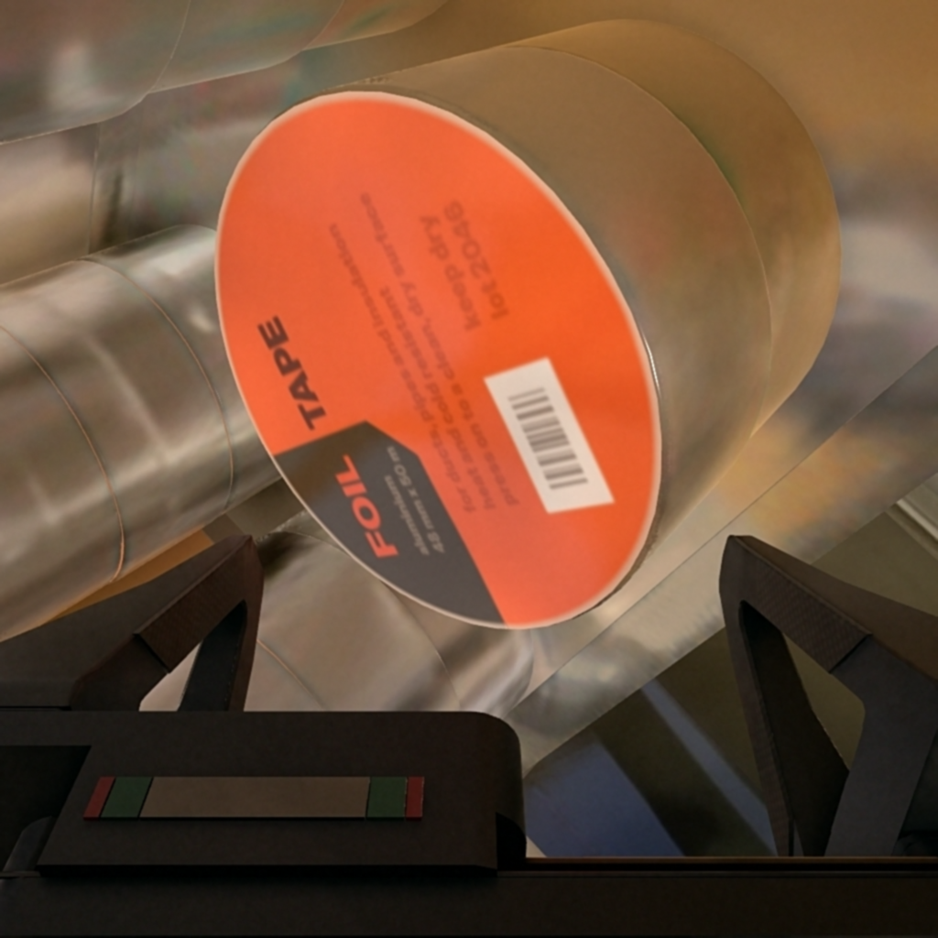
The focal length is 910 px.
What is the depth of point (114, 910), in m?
0.08
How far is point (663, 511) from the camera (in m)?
0.18
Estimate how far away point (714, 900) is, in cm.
8.4
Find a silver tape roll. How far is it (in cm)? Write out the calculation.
Pixel: (466, 283)
Edges: (433, 62), (572, 619)
Span in pixels = √((572 − 433)² + (619 − 62)²) = 574 px
Real span ≈ 11.9 cm
Distance = focal length × real span ÷ span in pixels = 910 × 11.9 ÷ 574 = 18.9 cm
